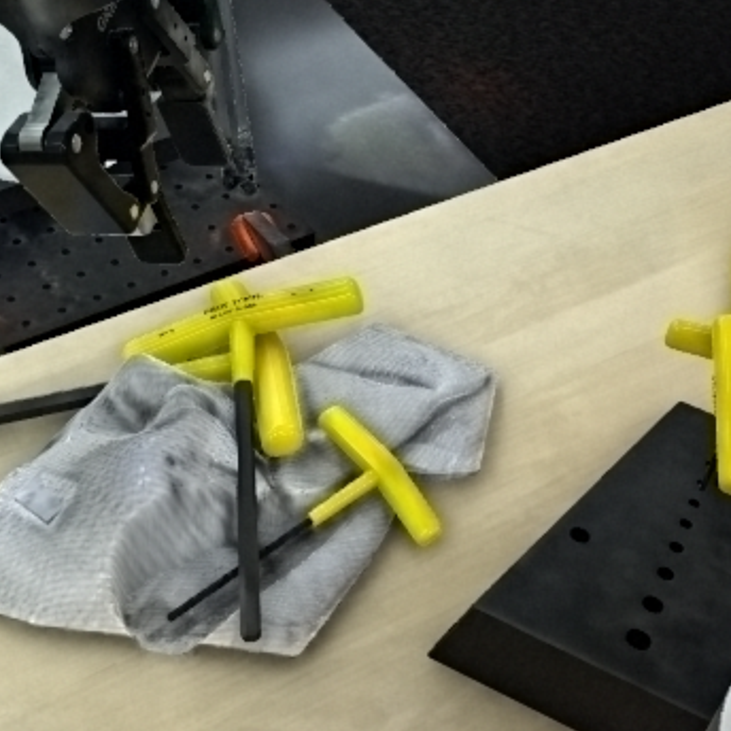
Compute the depth of the surface at (73,632) in camera coordinates. (Unit: centimeters) Digits only. 59
Quick one: depth of the grey cloth at (105,485)? (Unit: centimeters) Digits only. 59
Need depth of the surface at (211,536) from the camera. (Unit: centimeters) Digits only. 62
Find the distance between the surface at (315,154) and the camera. (Unit: centimeters) Digits only. 102
Work out how far the surface at (534,683) is from the camera's viewpoint. (Unit: centimeters) Digits only. 58
checking depth order, the surface at (315,717) or the surface at (394,90) nearer the camera? surface at (315,717)
The surface at (73,632) and the grey cloth at (105,485): distance? (Unit: centimeters) Digits only. 7
